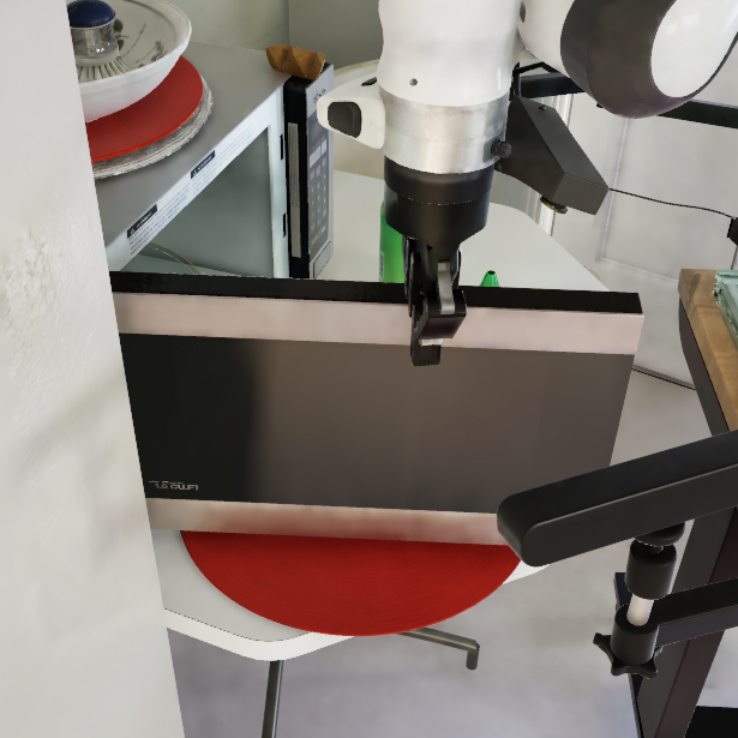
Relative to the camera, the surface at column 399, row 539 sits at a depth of 973 millimeters.
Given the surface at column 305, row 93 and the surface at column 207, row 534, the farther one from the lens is the surface at column 305, row 93.
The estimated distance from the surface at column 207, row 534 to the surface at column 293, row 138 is 488 millimeters.
